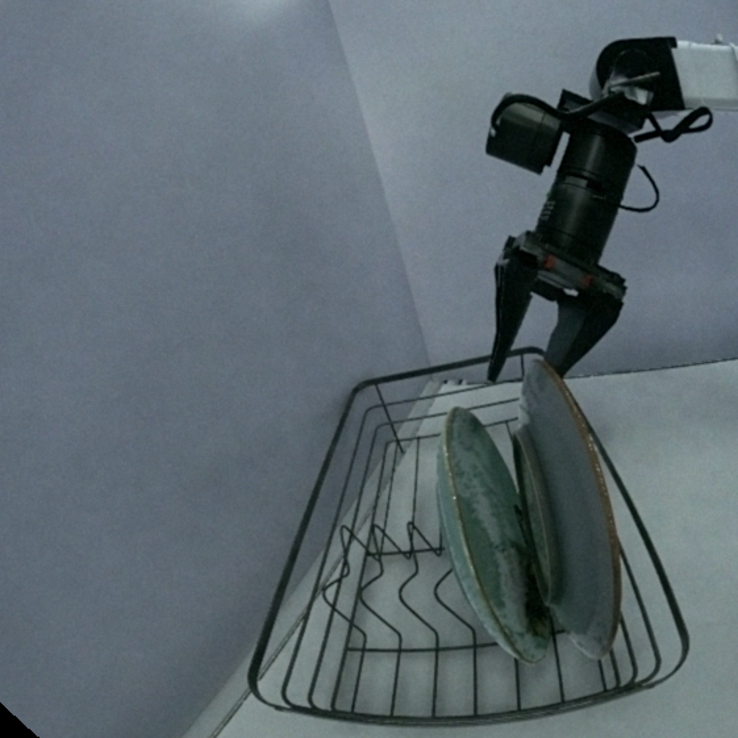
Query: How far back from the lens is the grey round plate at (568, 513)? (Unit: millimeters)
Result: 151 mm
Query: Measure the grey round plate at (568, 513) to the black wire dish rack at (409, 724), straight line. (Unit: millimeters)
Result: 136 mm
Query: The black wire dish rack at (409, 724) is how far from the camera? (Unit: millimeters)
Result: 132 mm
